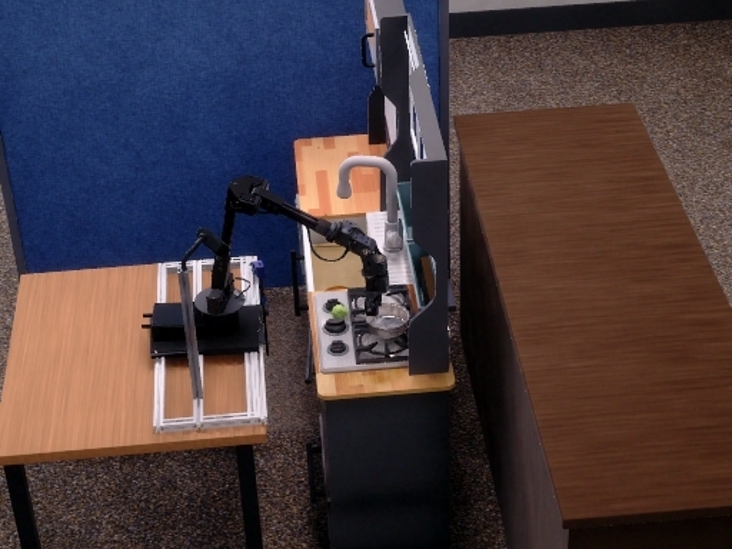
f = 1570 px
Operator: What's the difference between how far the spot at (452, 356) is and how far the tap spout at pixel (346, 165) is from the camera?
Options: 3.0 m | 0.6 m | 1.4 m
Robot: 0.6 m
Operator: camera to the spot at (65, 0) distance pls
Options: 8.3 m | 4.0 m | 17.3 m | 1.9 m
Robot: 4.0 m
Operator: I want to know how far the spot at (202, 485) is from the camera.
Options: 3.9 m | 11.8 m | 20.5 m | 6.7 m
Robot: 3.9 m
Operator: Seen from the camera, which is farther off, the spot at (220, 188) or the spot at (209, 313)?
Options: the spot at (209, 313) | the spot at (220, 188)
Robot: the spot at (220, 188)
